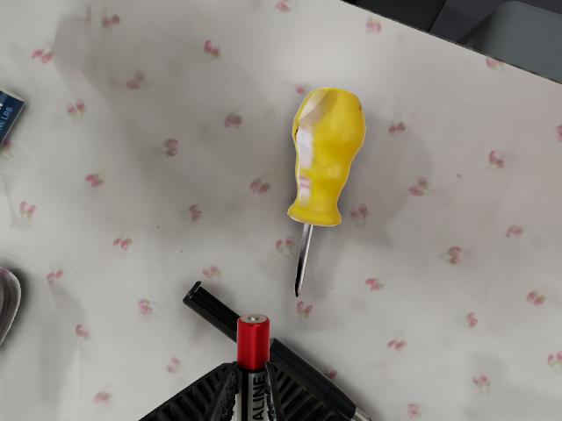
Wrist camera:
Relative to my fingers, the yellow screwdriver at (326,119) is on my right.
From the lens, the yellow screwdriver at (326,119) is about 15.1cm away.
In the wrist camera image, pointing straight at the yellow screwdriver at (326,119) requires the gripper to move up.
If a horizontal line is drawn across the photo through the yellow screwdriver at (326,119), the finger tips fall below it.
